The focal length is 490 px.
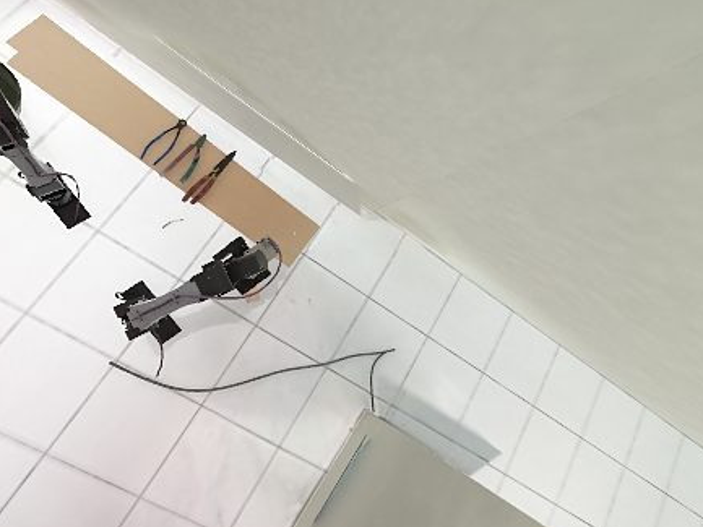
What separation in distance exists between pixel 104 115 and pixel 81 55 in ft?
0.697

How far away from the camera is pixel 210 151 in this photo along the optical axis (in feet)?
5.944

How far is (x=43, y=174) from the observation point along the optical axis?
1460 mm

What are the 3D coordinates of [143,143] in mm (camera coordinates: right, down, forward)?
(-740, -415, 1750)

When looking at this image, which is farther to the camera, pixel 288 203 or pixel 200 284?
pixel 288 203

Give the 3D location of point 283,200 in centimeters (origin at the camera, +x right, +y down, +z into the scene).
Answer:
(-29.6, -24.2, 188.0)

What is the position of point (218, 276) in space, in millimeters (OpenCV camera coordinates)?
(-343, 25, 1244)

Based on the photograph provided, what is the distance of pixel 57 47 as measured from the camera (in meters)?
1.687

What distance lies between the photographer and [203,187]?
1800mm

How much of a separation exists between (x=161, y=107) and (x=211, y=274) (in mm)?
851

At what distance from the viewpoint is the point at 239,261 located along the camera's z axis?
1309 millimetres

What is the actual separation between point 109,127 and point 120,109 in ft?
0.236

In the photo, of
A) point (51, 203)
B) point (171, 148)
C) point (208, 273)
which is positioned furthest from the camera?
point (171, 148)

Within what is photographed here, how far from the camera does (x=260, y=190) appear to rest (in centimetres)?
185.7

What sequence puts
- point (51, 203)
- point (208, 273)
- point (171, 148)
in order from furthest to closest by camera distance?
point (171, 148) > point (51, 203) > point (208, 273)

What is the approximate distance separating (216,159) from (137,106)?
0.305 meters

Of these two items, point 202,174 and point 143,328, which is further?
point 202,174

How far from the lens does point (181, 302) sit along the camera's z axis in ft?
4.121

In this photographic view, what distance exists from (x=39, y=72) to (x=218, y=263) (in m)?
0.998

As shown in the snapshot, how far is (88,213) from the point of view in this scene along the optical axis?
1673 millimetres

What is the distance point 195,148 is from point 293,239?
1.525 feet

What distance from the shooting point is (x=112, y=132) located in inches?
67.87
